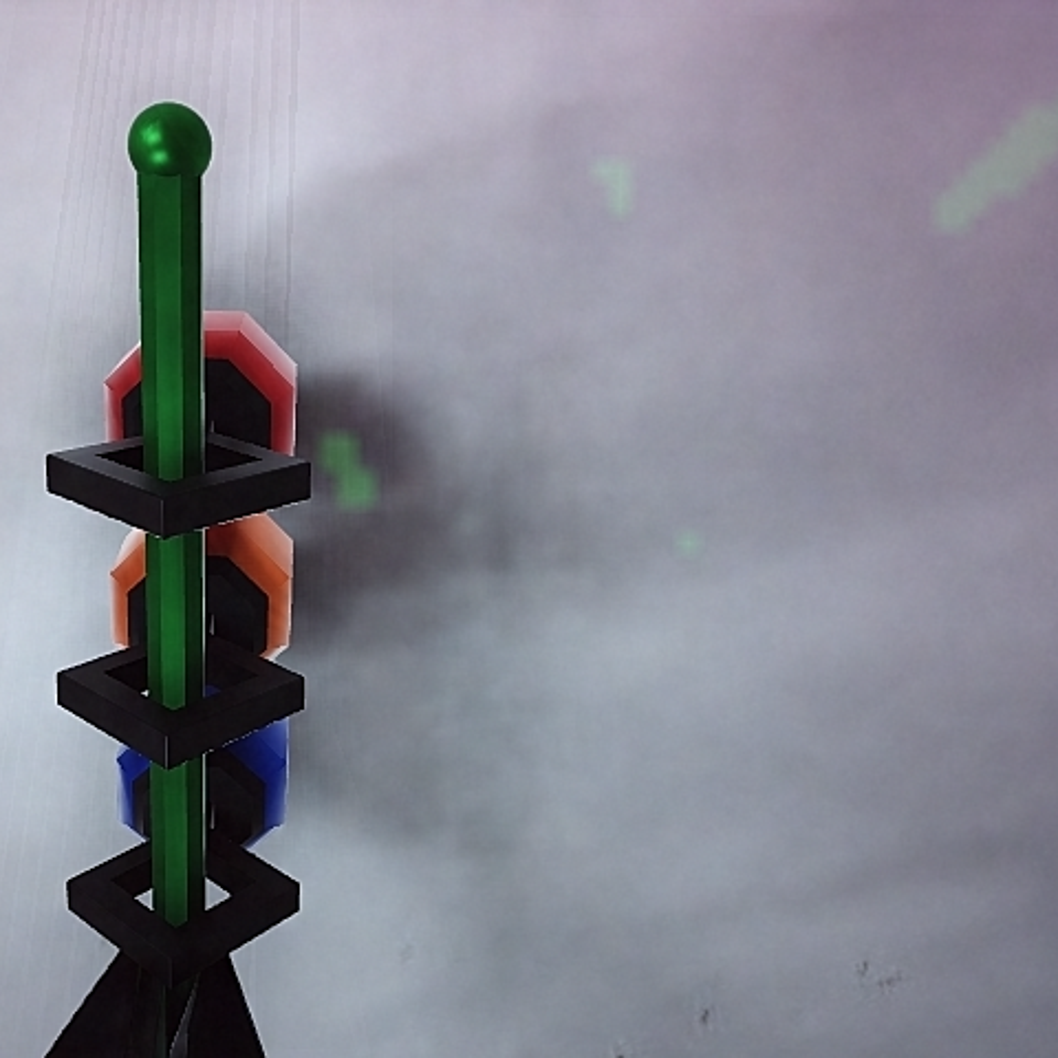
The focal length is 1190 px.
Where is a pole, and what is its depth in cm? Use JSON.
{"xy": [177, 380], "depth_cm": 7.9}
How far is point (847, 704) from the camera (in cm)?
14.1
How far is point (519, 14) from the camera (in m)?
0.12
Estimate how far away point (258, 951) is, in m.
0.15
